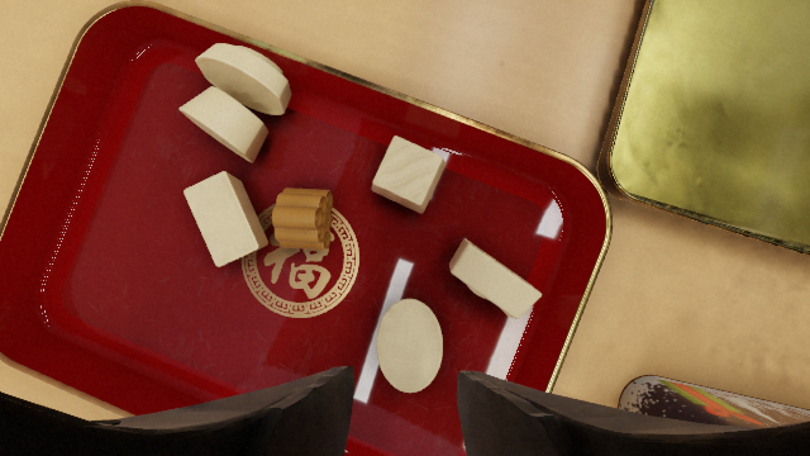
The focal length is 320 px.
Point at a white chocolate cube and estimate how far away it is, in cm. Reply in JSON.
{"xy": [417, 170], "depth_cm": 13.4}
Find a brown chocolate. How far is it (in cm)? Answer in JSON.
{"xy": [305, 207], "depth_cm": 13.4}
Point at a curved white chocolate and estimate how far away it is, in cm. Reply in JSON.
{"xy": [243, 63], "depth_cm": 12.7}
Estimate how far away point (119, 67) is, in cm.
15.3
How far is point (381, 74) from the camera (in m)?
0.155
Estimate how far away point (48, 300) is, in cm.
15.5
